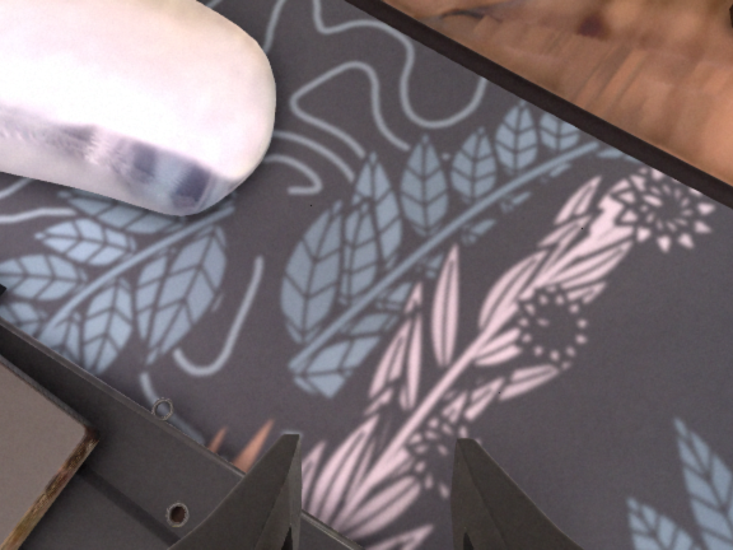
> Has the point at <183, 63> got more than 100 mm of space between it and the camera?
yep
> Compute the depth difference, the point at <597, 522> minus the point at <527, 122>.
about -34 mm
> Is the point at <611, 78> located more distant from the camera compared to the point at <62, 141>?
yep
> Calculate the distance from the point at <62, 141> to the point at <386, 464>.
about 115 mm
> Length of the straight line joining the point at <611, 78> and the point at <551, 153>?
about 33 mm
